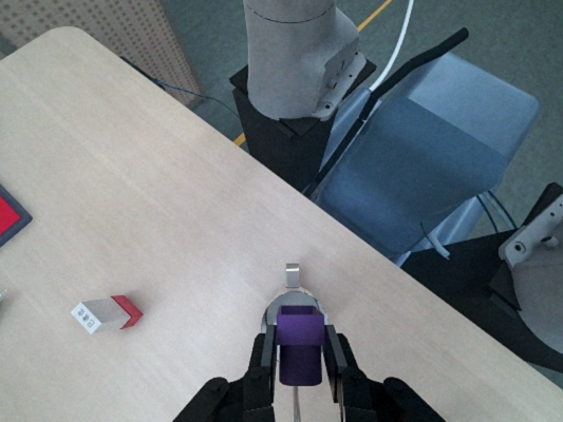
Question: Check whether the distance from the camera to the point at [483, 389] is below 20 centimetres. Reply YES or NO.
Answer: NO

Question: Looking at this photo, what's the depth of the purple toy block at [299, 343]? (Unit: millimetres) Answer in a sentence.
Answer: From where the picture was taken, the purple toy block at [299, 343] is about 145 millimetres away.

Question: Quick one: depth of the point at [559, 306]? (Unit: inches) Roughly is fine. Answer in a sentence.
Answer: Seen from the camera, the point at [559, 306] lies at a depth of 10 inches.

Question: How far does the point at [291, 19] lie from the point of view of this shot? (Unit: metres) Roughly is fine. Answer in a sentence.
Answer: The range from the camera to the point at [291, 19] is 0.24 metres.

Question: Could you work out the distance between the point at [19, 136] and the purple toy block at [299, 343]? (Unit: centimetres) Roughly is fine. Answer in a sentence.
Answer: The Euclidean distance from the point at [19, 136] to the purple toy block at [299, 343] measures 53 centimetres.

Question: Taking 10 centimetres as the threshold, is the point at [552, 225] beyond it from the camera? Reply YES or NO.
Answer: YES

